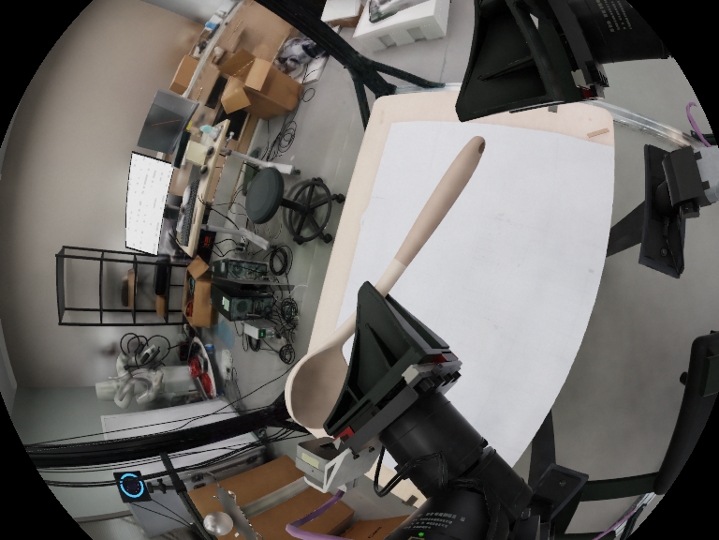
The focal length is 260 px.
Tell me the distance from the viewpoint to the surface at (232, 264). (in mm) Digits only.
1624
Estimate the distance between the camera and the black stool @ (267, 180). (in mm) Digits only.
1194
Using depth, how far is the steel utensil stand @ (215, 522) from the black stool @ (267, 180)? (in mm) Digits only.
1298
Between the surface at (196, 159) and the surface at (354, 245), what's the distance? (in mm) Digits only.
1375
Give me the range from the camera to the steel utensil stand @ (215, 522). (in mm) Digits only.
160
How far from the surface at (327, 377) is the surface at (318, 369)? (in mm) Digits only.
14
closer one? the surface at (318, 369) / the surface at (326, 482)
surface at (326, 482)
How far from the camera would you say the surface at (537, 493) is? (in mm) Digits only.
286
